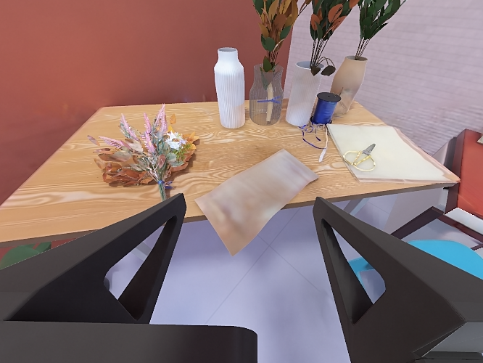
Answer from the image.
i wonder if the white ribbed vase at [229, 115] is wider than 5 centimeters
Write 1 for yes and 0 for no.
1
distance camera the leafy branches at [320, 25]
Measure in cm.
Close to 44.6 centimeters.
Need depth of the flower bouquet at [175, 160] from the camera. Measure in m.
0.417 meters, roughly.
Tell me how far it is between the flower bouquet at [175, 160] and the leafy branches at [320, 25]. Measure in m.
Around 0.527 meters, point to point.
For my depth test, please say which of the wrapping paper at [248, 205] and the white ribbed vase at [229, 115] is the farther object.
That would be the white ribbed vase.
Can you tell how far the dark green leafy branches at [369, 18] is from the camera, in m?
Roughly 0.515 meters from the viewpoint.
